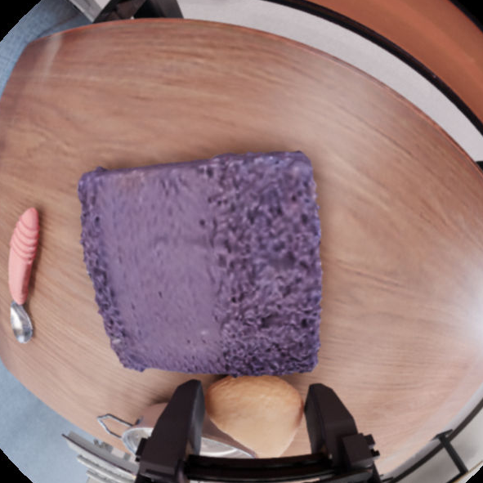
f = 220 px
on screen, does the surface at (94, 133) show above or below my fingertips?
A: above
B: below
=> A
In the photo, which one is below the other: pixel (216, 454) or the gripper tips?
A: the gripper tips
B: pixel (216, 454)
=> B
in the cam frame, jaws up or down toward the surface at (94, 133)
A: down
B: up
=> B
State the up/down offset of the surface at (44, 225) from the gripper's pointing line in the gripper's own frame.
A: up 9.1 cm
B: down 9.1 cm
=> A
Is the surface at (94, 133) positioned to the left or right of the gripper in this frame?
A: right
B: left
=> B
